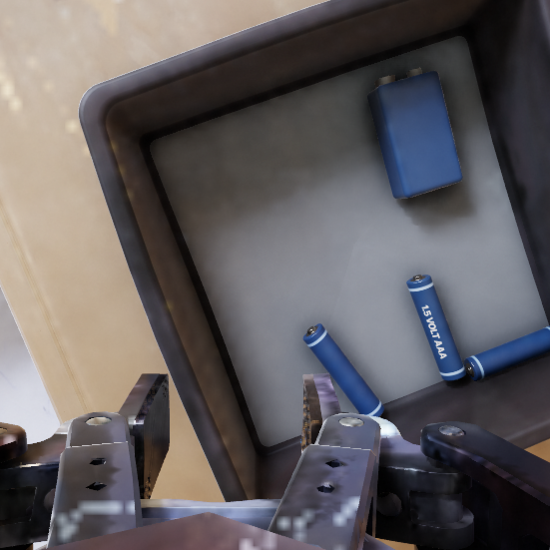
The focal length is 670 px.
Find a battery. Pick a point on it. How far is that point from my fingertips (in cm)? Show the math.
Where the fingertips would meet: pixel (235, 407), depth: about 18.2 cm
Battery: pixel (433, 319), depth: about 27.7 cm
Forward = object depth - fingertip depth = 27.7 - 18.2 = 9.5 cm
Right of the fingertips: about 7.8 cm
Down from the fingertips: about -1.7 cm
Total distance = sqrt(forward^2 + right^2 + down^2) = sqrt(9.5^2 + 7.8^2 + (-1.7)^2) = 12.4 cm
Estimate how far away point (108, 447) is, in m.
0.11
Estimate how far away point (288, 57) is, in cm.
24.2
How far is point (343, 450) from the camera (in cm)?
11.1
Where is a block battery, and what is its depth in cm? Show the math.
Position in the image: (417, 172)
Edge pixels: (401, 78), (429, 191)
Size in pixels = sqrt((429 - 401)^2 + (191 - 78)^2) = 116 px
Physical size: about 4.5 cm
Depth = focal length * physical size / size in pixels = 670 * 4.5 / 116 = 26.0 cm
